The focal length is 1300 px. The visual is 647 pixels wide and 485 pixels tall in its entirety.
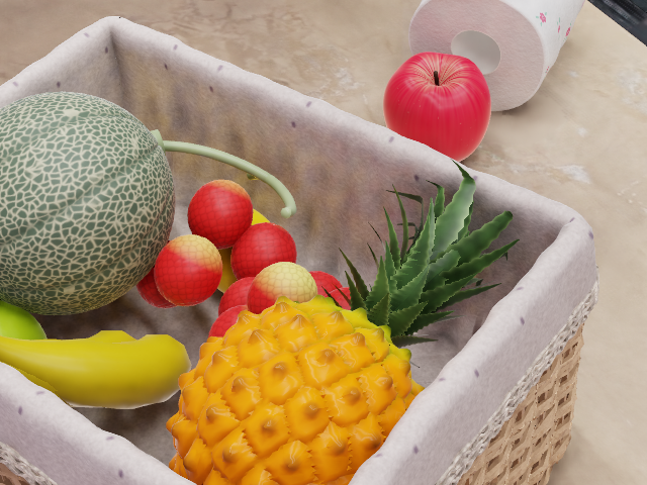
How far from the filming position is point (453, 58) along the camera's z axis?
3.049ft

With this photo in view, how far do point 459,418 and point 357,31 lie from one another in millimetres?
559

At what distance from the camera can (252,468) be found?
1.851ft

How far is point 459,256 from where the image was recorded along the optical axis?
64.8cm

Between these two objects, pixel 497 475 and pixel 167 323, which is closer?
pixel 497 475

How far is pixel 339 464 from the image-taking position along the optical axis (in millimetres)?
563

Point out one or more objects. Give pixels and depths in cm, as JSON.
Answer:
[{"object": "round green fruit", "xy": [119, 221], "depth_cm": 67.2}, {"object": "orange pineapple", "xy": [297, 429], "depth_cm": 56.0}]

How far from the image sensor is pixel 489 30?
94.3 centimetres

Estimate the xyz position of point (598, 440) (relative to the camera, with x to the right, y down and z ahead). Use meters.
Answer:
(0.164, 0.118, 0.771)

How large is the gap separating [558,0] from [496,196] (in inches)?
13.35

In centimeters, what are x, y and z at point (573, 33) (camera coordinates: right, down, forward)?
(20.5, -17.1, 106.2)

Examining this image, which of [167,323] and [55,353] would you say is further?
[167,323]

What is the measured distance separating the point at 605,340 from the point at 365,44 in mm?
356

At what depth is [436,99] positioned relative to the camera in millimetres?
899

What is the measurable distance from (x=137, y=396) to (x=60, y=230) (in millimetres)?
93

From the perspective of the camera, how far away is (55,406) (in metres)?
0.572

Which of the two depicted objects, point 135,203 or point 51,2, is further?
point 51,2

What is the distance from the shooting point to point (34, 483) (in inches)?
23.67
